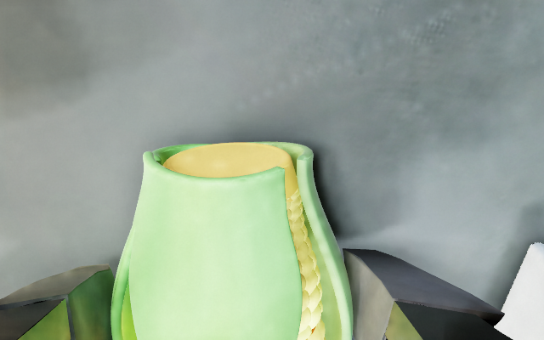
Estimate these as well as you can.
> what's the real distance the spot at pixel (x=224, y=107) to the spot at pixel (x=415, y=128)
Measure in millimeters. Just the number.
45
> What is the Euclidean distance between the spot at pixel (x=439, y=239) and the spot at pixel (x=418, y=258)? Measure in millimeters. Just the number.
7
> Work out how far the spot at pixel (x=224, y=107) is from the camera's viewpoint. Measure in millimeters. Just the number.
135
> What's the depth to the spot at pixel (x=128, y=109)? Measure in millimeters. Just the number.
136
